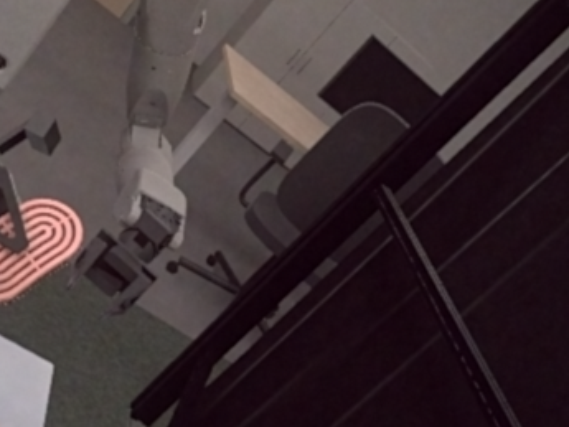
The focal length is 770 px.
- Which has the lower depth value, pixel (305, 365) or pixel (444, 319)?
= pixel (444, 319)
- Which has more distance from the camera: pixel (180, 5) or pixel (329, 330)?
= pixel (329, 330)
- Tell me which of pixel (134, 297) and pixel (291, 258) is more distant from the lens.
= pixel (291, 258)
- Is pixel (366, 327) less than 0.8 m away from where the picture was taken? Return a boolean.
= false
